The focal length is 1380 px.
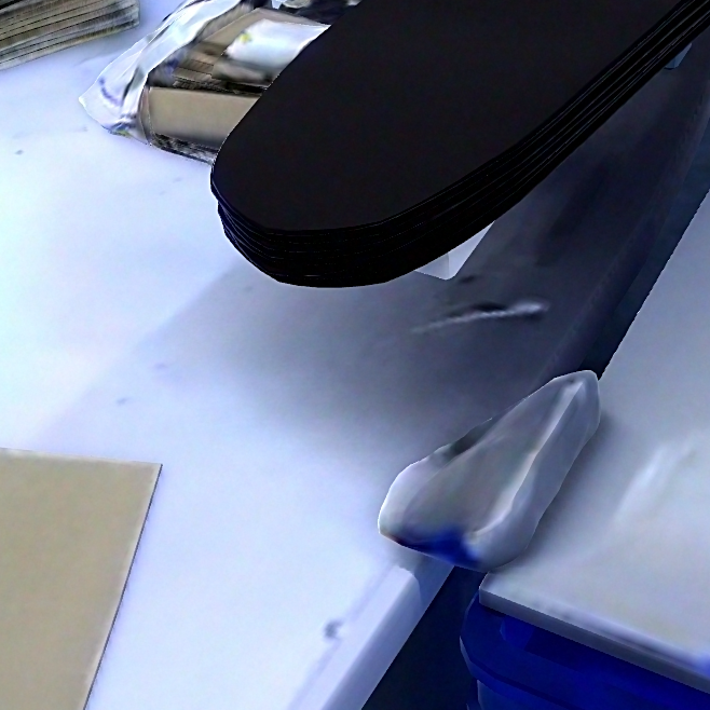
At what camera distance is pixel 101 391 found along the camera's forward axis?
846mm

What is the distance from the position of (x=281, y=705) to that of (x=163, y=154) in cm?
48.3

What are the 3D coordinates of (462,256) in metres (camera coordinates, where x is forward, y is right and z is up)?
(0.739, 0.057, 0.053)

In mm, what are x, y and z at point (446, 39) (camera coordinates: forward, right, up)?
(796, 53, 182)

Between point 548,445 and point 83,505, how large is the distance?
0.873 ft

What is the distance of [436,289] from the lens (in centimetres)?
88.9

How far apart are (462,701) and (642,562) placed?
0.541 m

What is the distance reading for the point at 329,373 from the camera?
2.760 ft

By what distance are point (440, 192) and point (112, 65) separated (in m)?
0.488

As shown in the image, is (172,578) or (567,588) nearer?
(567,588)

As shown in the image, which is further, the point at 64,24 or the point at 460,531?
the point at 64,24

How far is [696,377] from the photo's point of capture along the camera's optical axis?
78.3 centimetres

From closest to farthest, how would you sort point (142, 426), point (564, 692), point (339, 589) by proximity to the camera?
point (564, 692) → point (339, 589) → point (142, 426)

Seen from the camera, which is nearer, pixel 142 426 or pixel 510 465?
pixel 510 465

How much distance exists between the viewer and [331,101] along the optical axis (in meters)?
0.757

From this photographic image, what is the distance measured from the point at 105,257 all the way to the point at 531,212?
0.292 meters

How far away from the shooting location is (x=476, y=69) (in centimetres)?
77.0

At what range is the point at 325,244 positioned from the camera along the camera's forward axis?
2.251 feet

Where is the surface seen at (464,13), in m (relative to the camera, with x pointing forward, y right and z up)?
(0.816, 0.065, 0.202)

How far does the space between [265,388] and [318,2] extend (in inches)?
14.98

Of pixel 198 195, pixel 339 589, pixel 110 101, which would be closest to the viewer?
pixel 339 589

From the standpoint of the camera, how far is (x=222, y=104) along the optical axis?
979 millimetres

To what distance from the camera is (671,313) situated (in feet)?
2.697
